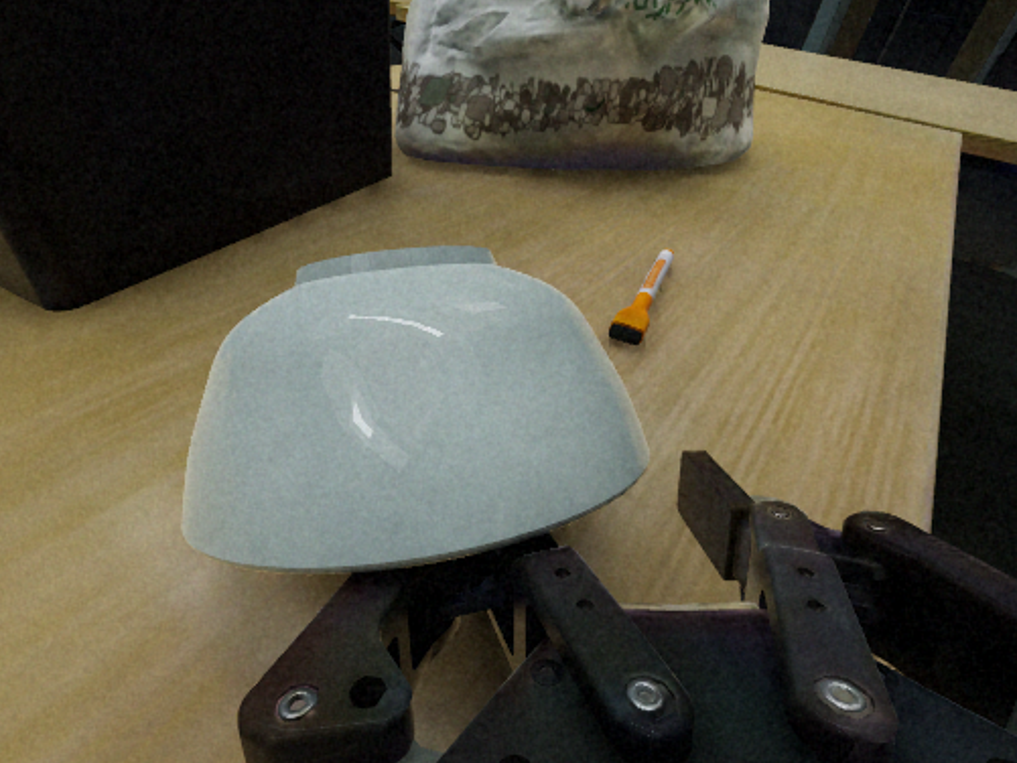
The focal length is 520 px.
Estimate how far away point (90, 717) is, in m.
0.136
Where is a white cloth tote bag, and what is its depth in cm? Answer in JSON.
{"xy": [618, 19], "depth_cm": 39.7}
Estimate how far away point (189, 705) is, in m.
0.140
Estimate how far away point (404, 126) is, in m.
0.473
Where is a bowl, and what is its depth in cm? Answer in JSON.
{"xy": [514, 384], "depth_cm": 10.7}
